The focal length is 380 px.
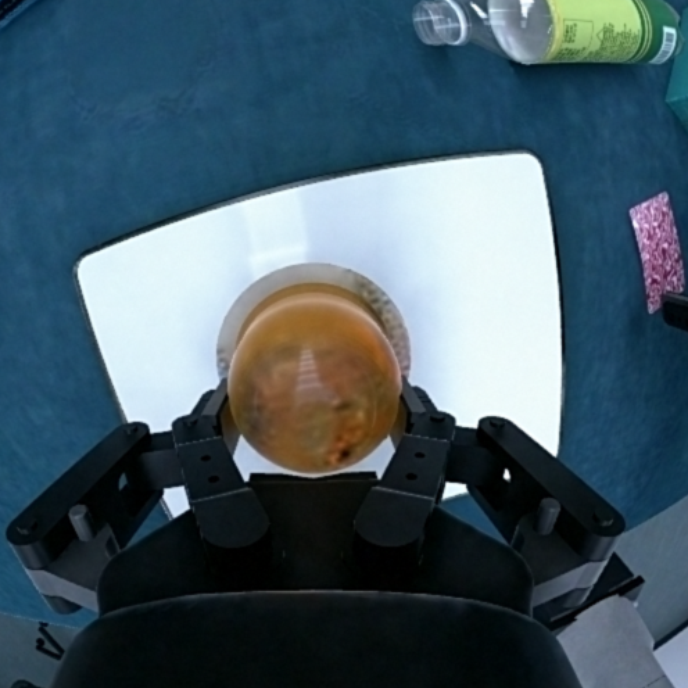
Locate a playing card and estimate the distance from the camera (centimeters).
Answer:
(658, 237), 22.2 centimeters

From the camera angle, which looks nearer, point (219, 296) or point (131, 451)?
point (131, 451)

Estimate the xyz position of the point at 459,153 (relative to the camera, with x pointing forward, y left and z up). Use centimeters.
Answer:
(19.3, -6.7, 10.8)

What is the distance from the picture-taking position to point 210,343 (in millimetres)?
208

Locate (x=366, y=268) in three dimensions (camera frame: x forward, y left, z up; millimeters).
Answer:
(206, -13, 41)

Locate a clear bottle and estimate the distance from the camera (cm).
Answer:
(529, 28), 13.6 cm

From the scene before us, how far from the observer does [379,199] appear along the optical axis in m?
0.20

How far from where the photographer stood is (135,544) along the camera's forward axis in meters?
0.06

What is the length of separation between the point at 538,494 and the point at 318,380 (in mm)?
70

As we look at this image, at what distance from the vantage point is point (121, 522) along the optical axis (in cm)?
8.3

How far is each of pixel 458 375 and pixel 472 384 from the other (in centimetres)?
1.2

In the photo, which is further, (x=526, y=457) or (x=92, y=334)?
(x=92, y=334)

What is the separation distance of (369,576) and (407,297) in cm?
17.2

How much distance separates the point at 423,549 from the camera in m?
0.06

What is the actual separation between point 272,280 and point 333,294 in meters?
0.03

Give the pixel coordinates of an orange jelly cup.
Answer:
[285, 353]

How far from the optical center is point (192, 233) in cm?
19.1

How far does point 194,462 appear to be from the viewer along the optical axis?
80mm

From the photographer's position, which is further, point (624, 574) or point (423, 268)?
point (624, 574)

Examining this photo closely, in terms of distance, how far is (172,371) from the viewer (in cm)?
20.9
